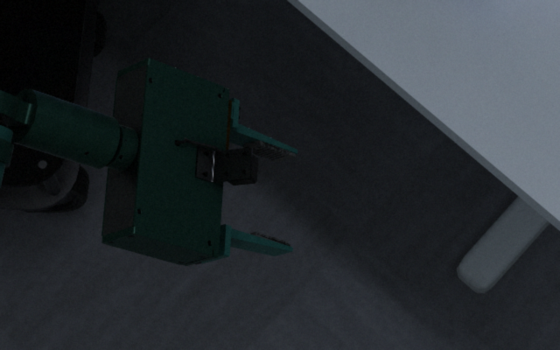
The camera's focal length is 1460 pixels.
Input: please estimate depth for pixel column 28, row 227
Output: 238 cm
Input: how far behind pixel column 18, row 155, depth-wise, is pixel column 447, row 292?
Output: 32 cm
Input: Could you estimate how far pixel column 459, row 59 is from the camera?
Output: 167 cm
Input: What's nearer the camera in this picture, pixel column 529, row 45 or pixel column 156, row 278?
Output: Pixel column 529, row 45
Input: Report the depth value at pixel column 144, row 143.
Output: 117 cm
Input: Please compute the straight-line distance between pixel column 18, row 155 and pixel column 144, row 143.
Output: 89 cm
